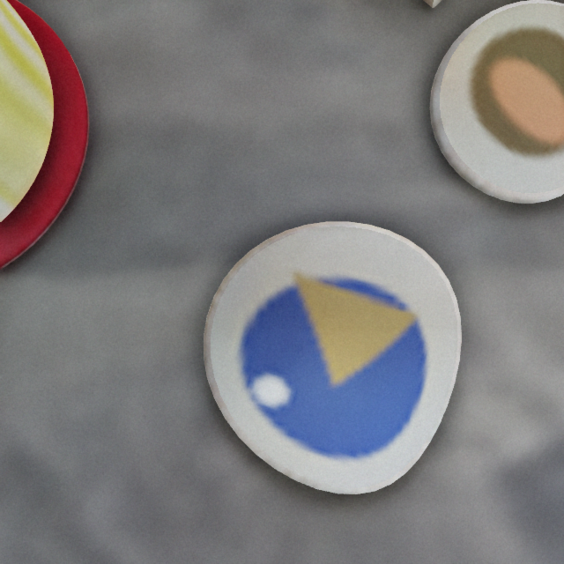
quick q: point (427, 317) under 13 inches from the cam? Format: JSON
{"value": true}
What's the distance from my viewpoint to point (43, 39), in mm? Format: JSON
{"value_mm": 152}
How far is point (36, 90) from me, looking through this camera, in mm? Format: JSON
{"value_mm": 131}
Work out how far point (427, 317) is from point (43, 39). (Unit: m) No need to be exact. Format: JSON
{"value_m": 0.12}
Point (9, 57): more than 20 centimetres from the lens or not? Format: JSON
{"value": false}
